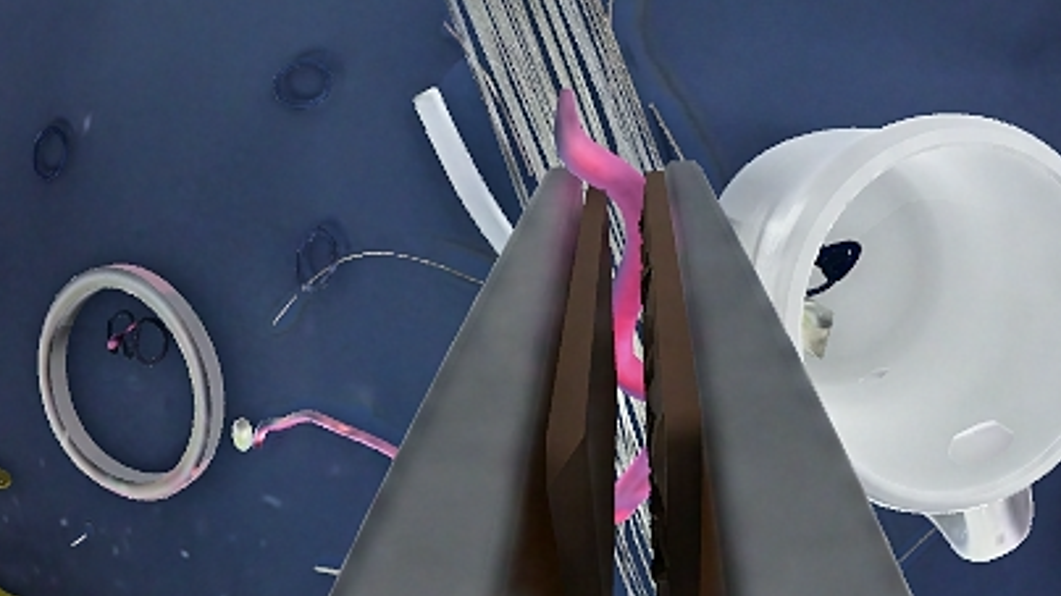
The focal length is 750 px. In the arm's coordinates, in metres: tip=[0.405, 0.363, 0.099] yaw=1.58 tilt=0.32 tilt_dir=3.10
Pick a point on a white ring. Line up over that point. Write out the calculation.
White ring: at (106, 468)
Spot straight below the gripper: (626, 228)
Error right in the picture ≈ -0.210 m
Error up in the picture ≈ -0.079 m
Picture right, in the arm's axes = (cos(yaw), sin(yaw)) = (cos(1.58), sin(1.58)) = (-0.009, 1.000)
Picture up, in the arm's axes = (-sin(yaw), cos(yaw)) = (-1.000, -0.009)
Move = error right × picture right + error up × picture up = -0.210 × (-0.009, 1.000) + (-0.079) × (-1.000, -0.009) = (0.081, -0.209) m
Goal = tip + move = (0.405, 0.363) + (0.081, -0.209) = (0.486, 0.154) m
Distance to move = √(0.081² + (-0.209)²) = 0.224 m
Lined up already (within 0.02 m)? 0.224 ≥ 0.02, so no
